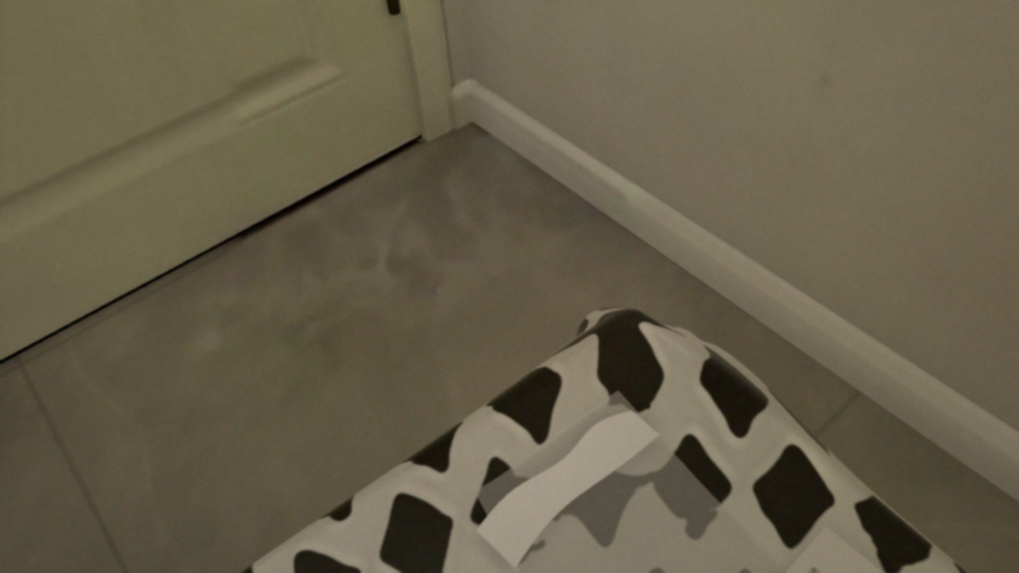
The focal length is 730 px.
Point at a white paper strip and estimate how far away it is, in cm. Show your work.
Location: (525, 521)
Edge pixels: (493, 547), (636, 415)
Span in the image = √((636 - 493)² + (547 - 415)²) = 195 px
Physical span ≈ 8.3 cm
Depth = focal length · physical span / span in the image = 730 · 8.3 / 195 = 31.1 cm
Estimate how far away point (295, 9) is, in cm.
101.9
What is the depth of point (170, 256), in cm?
110.8
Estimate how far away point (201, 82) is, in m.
0.989
